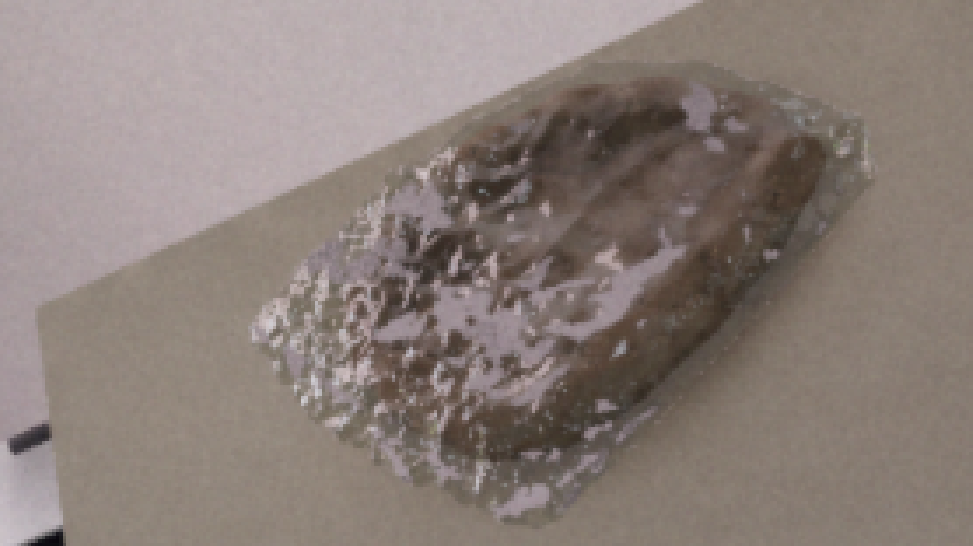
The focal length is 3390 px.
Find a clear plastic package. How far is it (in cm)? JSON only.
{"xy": [656, 190], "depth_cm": 160.0}
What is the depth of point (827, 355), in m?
1.55
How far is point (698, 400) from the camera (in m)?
1.57
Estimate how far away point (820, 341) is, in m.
1.56
